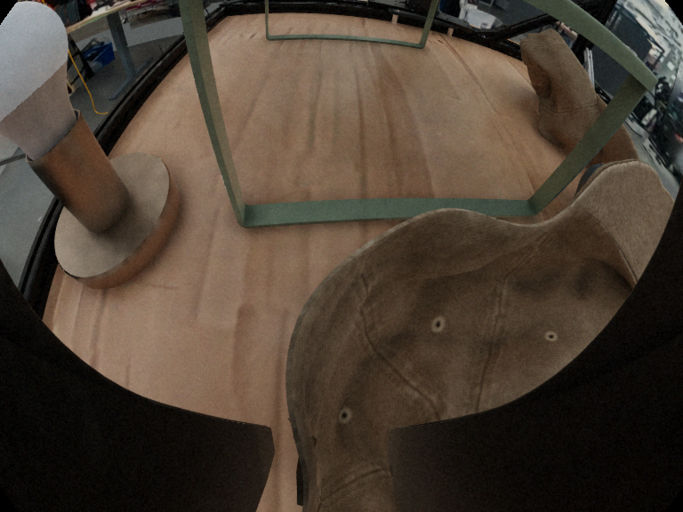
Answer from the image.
Question: What left/right and up/down correction puts the lamp at (123,230) dead ahead of the jaws?
A) right 12.5 centimeters and down 6.6 centimeters
B) left 12.5 centimeters and down 6.6 centimeters
C) right 12.5 centimeters and up 6.6 centimeters
D) left 12.5 centimeters and up 6.6 centimeters
Answer: D) left 12.5 centimeters and up 6.6 centimeters

Question: Along the approach direction, how far must the gripper still advance to reach the lamp at (123,230)?
A) 19.6 centimeters
B) 3.7 centimeters
C) 11.3 centimeters
D) 6.5 centimeters
Answer: D) 6.5 centimeters

Question: fingertips to point (88,209) under 7 centimeters?
A) No
B) Yes
Answer: A) No

Question: Is point (341,166) less than 10 centimeters away from the gripper tips or not?
A) Yes
B) No
Answer: B) No

Question: Estimate how much forward motion is left before the fingertips draw level with point (439,248).
Answer: 2.1 centimeters.

